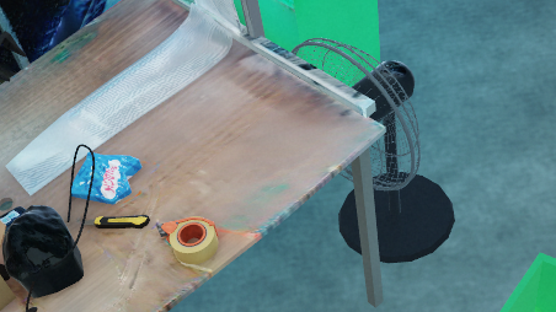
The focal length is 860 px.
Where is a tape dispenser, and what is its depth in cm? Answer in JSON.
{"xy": [203, 248], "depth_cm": 212.1}
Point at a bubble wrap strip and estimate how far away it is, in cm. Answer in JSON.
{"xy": [91, 128], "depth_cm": 253.3}
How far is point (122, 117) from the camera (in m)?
2.527
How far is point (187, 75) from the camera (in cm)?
257.7
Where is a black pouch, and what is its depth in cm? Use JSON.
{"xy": [33, 263], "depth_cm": 216.7}
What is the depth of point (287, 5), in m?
2.968
